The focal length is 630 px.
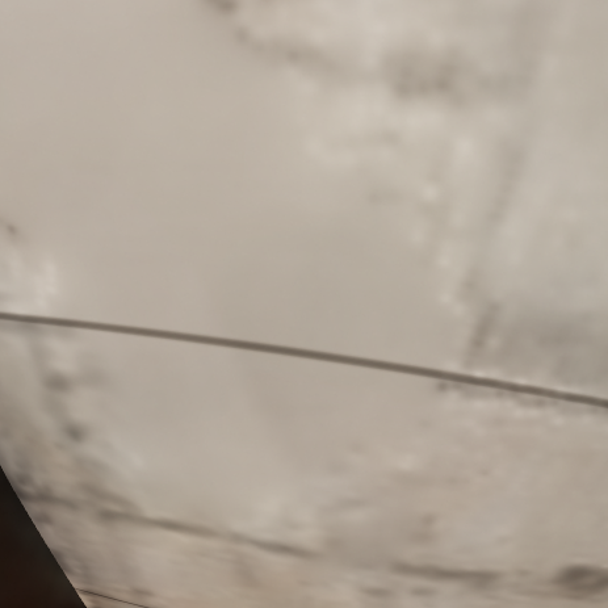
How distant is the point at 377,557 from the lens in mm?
116

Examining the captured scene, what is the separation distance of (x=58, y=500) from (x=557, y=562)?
10.7 centimetres

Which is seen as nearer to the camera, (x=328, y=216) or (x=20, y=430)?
(x=328, y=216)

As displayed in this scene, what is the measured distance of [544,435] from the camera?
0.086 m

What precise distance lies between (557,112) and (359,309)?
3.5cm

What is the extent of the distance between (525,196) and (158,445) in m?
0.075

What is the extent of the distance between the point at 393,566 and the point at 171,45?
101 millimetres

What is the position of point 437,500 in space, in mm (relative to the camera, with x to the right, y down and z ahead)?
(23, 32, 100)

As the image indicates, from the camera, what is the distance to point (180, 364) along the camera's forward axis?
9.4 centimetres

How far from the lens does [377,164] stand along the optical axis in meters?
0.067

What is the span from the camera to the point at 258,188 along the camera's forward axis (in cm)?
7.3

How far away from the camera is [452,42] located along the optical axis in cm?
5.7

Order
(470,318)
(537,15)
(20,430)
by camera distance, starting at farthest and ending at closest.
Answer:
(20,430) → (470,318) → (537,15)

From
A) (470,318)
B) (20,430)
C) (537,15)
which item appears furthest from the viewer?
(20,430)

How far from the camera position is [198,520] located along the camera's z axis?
0.398ft

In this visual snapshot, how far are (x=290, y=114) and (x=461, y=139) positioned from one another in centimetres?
1.8

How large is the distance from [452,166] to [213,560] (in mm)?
104

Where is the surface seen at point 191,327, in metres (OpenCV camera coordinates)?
(-0.016, 0.003, 0.088)

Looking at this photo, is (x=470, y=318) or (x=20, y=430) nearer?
(x=470, y=318)

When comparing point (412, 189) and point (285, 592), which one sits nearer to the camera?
point (412, 189)

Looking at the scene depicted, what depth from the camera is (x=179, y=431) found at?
10.4cm

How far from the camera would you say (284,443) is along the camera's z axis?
0.100 m

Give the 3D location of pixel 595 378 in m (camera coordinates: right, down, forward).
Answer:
(0.039, 0.009, 0.077)
